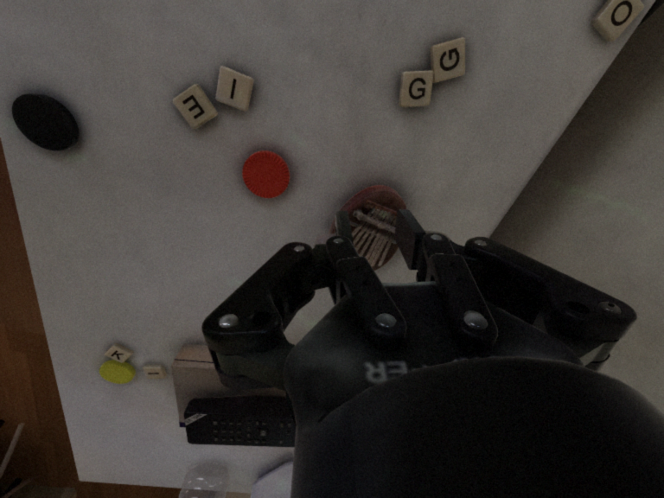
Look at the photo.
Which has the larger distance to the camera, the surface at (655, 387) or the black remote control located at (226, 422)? The black remote control located at (226, 422)
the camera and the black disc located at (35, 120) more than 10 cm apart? Yes
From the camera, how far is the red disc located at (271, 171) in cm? 19.1 cm
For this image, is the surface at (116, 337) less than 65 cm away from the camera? Yes
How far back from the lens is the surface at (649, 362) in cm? 15.8 cm
